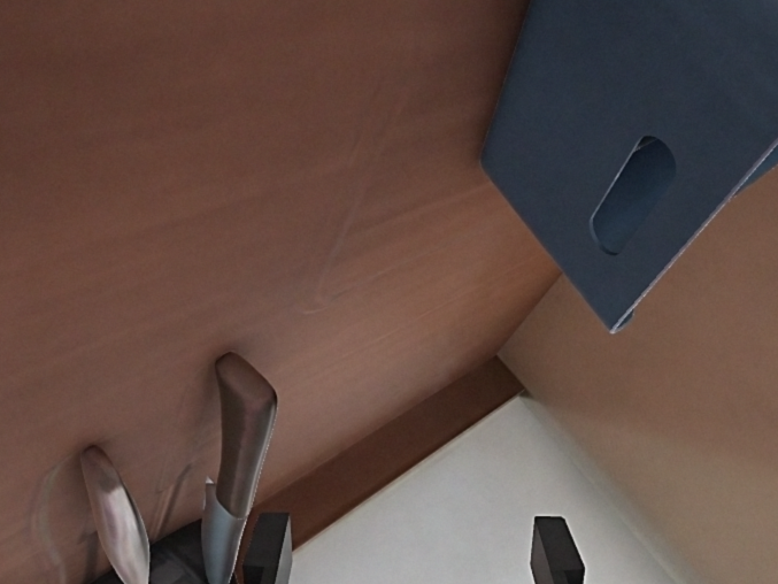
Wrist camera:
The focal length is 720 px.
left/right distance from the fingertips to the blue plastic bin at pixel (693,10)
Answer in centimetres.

right by 8.8 centimetres

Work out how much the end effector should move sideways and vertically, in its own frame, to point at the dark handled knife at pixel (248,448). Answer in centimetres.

left by 7.8 centimetres, down by 7.6 centimetres

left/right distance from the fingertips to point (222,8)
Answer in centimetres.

left by 4.8 centimetres

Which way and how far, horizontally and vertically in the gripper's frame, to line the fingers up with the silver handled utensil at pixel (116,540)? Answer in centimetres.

left by 13.5 centimetres, down by 10.3 centimetres

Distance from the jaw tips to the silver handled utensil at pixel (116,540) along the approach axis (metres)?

0.134 metres

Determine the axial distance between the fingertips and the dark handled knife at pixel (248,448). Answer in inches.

6.7 inches

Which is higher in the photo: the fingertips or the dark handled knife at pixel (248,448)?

the dark handled knife at pixel (248,448)

